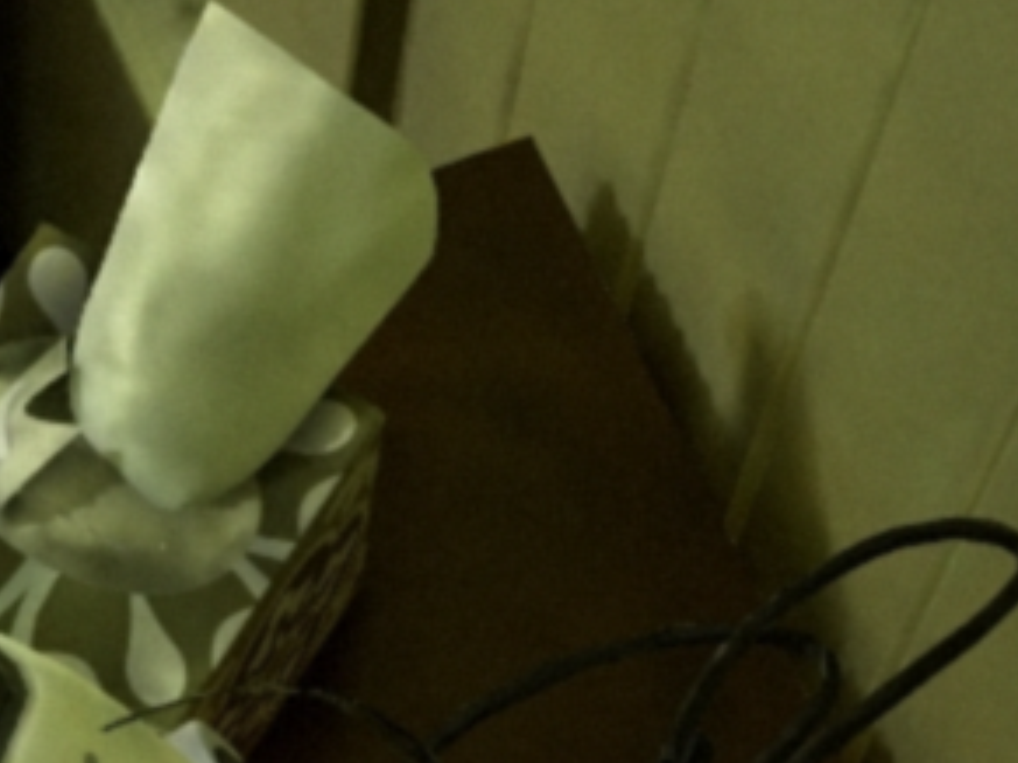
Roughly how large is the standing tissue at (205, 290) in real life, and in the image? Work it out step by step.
Real size ~ 11.6 cm
Edges: (94, 447), (345, 94)
Size in pixels = sqrt((345 - 94)**2 + (447 - 94)**2) = 433 px
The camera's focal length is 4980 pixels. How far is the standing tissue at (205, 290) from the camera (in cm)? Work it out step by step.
Distance = focal length * real size / size in pixels = 4980 * 11.6 / 433 = 133.4 cm
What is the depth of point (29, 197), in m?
2.553
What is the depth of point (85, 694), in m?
1.079
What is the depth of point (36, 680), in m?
1.066
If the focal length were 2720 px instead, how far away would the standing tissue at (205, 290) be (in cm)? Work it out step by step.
Distance = focal length * real size / size in pixels = 2720 * 11.6 / 433 = 72.9 cm
